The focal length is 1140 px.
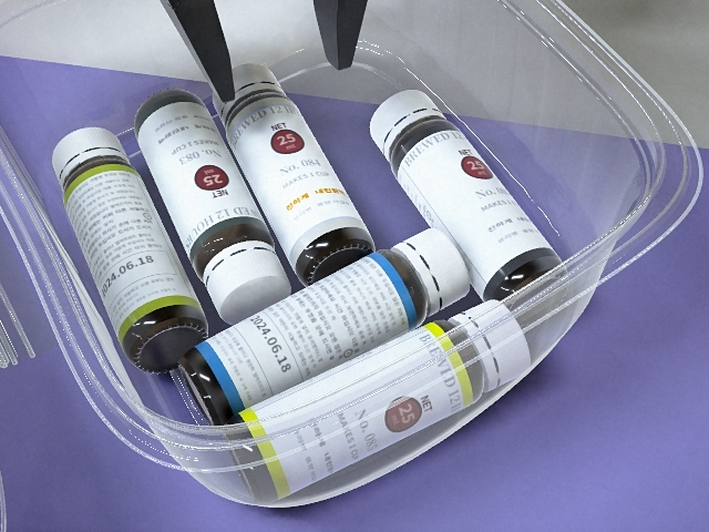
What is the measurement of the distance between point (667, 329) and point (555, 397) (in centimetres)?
3.9

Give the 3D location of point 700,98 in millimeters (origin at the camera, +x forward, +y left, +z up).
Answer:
(372, -114, 55)

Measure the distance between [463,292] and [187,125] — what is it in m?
0.097

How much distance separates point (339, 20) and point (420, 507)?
13.4cm

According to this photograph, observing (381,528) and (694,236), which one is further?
(694,236)

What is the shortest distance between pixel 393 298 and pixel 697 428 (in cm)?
8.7

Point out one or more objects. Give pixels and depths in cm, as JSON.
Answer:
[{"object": "white bottle", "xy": [315, 192], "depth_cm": 32.0}]

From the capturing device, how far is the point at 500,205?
1.030 ft

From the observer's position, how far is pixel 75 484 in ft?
0.982

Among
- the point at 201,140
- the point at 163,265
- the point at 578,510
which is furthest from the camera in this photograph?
the point at 201,140

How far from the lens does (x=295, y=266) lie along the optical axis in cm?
31.7

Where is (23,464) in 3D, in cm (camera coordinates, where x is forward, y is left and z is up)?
(30.4, 8.8, -5.3)

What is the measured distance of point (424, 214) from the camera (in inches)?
12.92

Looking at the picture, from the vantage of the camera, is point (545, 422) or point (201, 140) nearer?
point (545, 422)

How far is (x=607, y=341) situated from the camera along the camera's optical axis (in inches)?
12.44

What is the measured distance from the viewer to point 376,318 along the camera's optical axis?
29.9cm

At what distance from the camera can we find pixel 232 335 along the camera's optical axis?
29.4 centimetres

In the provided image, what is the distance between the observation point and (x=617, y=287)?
326 millimetres
